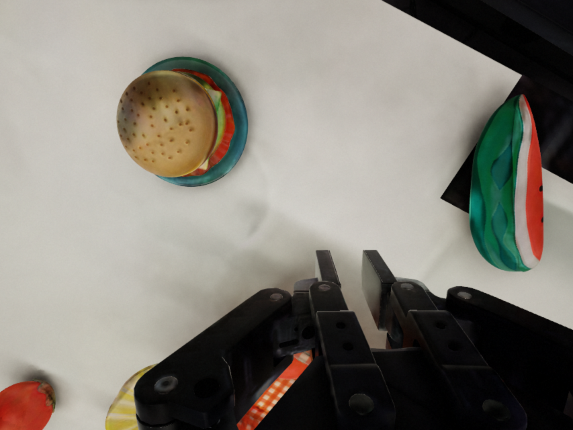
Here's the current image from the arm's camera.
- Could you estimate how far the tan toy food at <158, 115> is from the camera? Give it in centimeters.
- 21.0 centimeters
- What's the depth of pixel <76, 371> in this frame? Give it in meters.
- 0.354 meters
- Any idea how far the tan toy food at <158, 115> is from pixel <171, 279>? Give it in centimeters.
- 16.5 centimeters
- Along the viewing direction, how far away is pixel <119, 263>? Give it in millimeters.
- 316 millimeters
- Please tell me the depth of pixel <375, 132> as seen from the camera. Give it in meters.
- 0.268 meters
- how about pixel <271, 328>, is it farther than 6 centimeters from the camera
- yes
